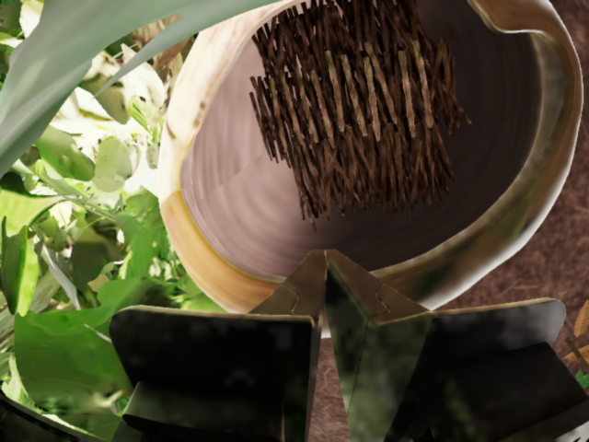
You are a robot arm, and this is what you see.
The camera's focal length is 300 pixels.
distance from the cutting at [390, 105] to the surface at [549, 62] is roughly 16 cm
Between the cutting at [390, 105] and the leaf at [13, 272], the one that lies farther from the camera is the cutting.
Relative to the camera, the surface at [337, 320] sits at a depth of 8 cm.
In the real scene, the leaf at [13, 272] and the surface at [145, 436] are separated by 15 cm, point to point.
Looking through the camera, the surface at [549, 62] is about 14 cm away.
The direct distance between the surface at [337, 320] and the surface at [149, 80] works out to 24 cm.
